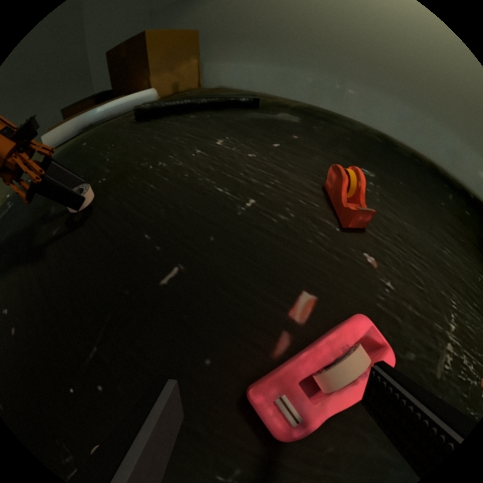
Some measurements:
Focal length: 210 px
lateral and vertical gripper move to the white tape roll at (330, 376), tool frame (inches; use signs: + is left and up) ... (-1.6, -1.0)
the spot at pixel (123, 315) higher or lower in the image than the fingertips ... higher
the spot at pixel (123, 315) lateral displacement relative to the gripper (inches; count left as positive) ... 4.7
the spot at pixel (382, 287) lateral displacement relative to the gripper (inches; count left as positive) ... -5.4
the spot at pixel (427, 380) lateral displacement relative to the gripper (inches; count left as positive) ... -6.8
